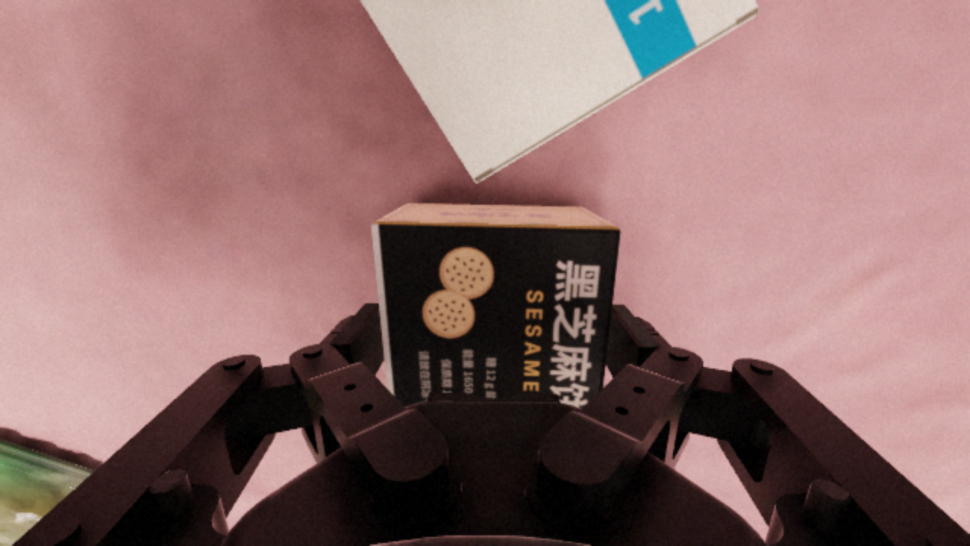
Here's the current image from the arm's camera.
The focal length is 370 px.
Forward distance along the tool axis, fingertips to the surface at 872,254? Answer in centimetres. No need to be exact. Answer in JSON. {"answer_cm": 3}
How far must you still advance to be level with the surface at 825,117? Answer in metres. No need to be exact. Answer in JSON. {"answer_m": 0.03}
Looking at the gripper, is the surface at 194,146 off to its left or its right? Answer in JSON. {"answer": "left"}
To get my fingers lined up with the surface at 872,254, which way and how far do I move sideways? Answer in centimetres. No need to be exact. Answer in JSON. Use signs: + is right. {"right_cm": 18}
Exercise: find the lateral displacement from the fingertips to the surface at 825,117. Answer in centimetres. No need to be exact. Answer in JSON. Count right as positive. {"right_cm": 14}
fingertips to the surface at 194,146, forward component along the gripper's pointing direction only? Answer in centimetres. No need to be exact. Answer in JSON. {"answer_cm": 3}
